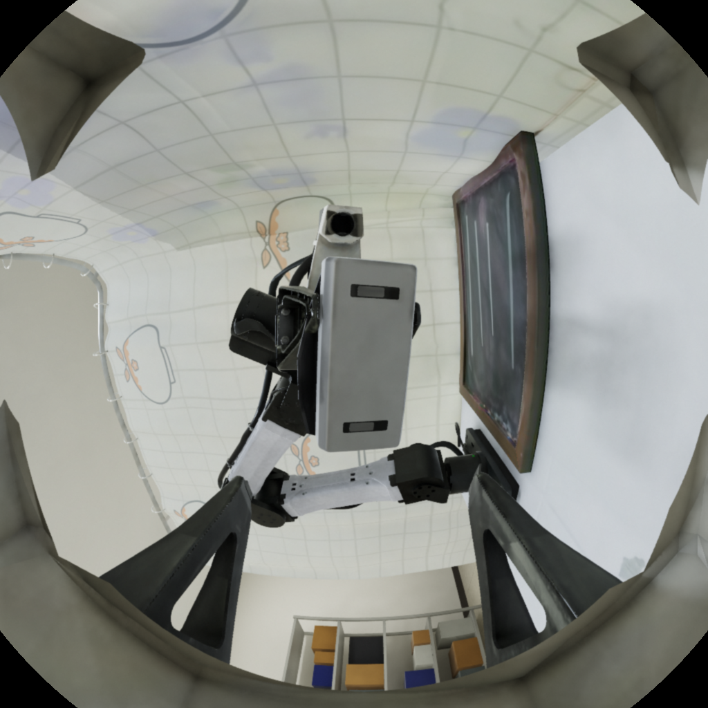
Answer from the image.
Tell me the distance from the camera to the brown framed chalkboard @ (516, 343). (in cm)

35.0 cm or so.

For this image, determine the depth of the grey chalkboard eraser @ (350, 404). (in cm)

I'd estimate 16.8 cm.

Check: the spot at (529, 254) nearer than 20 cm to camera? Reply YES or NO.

NO

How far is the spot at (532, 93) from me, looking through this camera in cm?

It's roughly 16.6 cm from the lens.

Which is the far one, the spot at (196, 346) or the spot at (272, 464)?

Probably the spot at (196, 346).

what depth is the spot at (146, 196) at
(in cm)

Approximately 35.1 cm.

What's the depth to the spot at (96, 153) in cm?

It's about 20.8 cm away.

